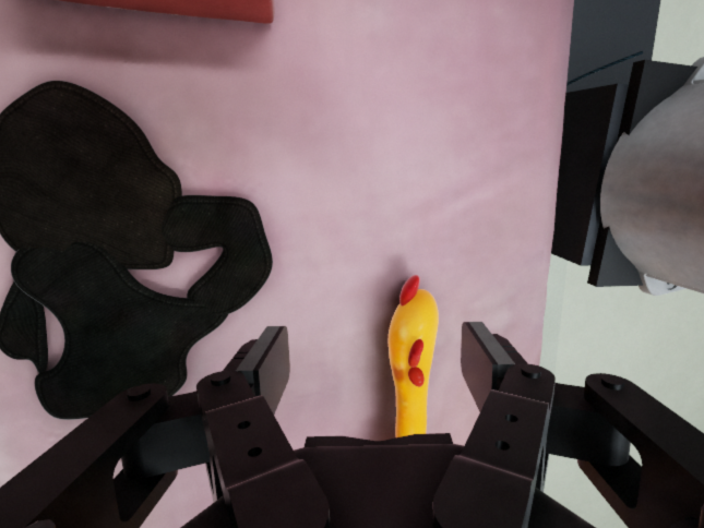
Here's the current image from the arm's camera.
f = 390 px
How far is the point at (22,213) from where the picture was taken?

22.4 centimetres

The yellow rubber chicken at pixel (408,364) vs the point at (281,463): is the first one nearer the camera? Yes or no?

no

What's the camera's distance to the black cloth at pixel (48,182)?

22.2 centimetres

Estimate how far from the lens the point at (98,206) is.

22.7 centimetres

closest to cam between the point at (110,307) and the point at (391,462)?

the point at (391,462)

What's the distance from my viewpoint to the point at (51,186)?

22.2 centimetres

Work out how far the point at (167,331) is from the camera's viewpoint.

25.5 centimetres

